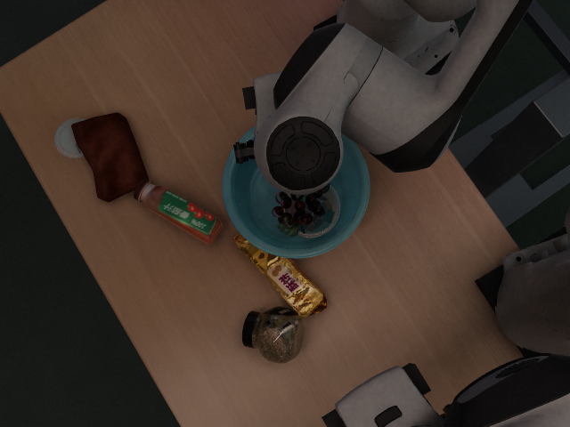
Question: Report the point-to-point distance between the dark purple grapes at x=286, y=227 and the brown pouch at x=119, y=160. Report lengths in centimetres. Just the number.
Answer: 30.8

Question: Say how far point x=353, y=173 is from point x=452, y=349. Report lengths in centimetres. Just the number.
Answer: 31.8

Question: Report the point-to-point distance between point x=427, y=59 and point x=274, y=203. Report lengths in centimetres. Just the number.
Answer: 35.4

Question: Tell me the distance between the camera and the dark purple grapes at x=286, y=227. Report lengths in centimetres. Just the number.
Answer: 97.8

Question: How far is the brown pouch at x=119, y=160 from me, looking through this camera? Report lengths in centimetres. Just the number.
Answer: 106.9

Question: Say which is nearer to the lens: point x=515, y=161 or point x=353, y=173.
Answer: point x=353, y=173

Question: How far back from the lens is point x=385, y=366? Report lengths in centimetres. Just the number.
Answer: 101.5

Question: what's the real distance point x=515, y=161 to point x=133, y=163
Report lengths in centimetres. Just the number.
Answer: 71.5

